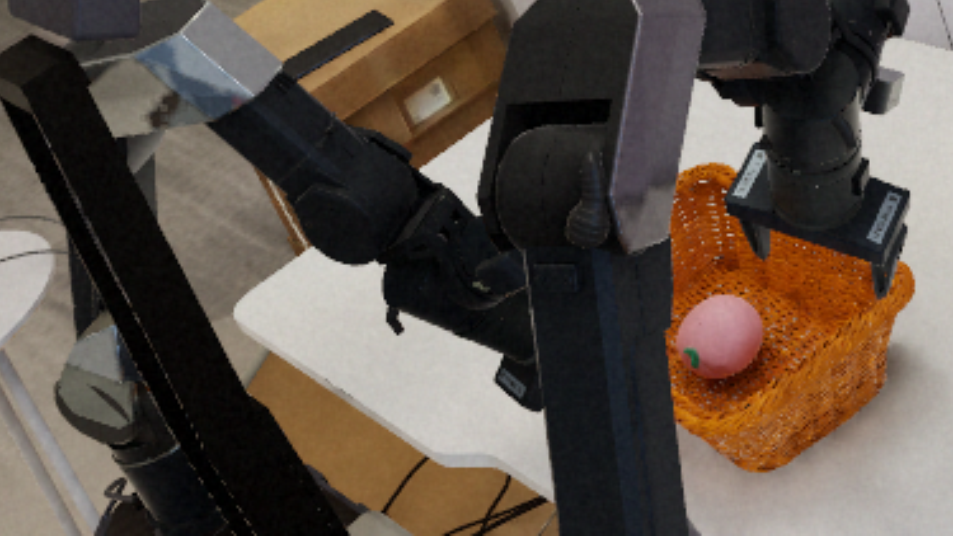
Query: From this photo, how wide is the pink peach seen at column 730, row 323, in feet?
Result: 0.2 feet
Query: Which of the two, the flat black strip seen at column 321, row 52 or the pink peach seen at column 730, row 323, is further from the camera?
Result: The flat black strip
